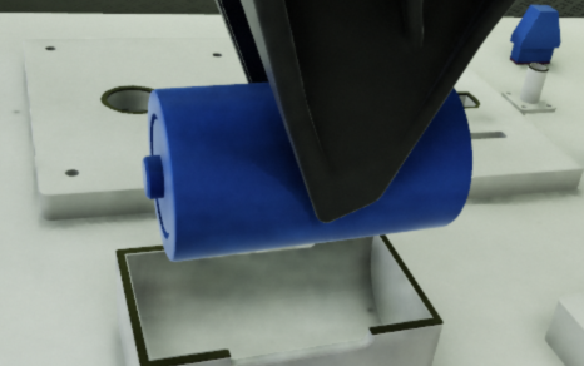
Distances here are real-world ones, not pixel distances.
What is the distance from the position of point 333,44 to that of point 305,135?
0.016 metres

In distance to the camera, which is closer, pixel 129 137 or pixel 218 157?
pixel 218 157

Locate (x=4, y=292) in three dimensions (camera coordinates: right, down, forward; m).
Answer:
(-0.070, 0.027, 0.196)

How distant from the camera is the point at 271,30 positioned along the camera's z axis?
108 mm

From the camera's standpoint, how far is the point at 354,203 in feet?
0.471

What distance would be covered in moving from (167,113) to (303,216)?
3.0cm

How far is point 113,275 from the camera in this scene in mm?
206

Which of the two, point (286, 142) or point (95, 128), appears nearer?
point (286, 142)

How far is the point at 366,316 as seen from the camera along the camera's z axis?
19.9 cm

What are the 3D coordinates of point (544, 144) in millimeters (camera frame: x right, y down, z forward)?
(91, -14, 278)

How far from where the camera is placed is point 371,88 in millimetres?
129

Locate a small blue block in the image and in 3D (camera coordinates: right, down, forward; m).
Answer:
(545, 26), at (0.116, -0.072, 0.358)

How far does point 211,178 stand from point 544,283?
0.124 metres

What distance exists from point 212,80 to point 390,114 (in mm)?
168

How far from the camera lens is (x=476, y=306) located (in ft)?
0.686

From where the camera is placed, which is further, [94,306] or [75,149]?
[75,149]

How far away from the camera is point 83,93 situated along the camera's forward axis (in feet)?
0.896

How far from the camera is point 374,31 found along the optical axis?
12.3 cm
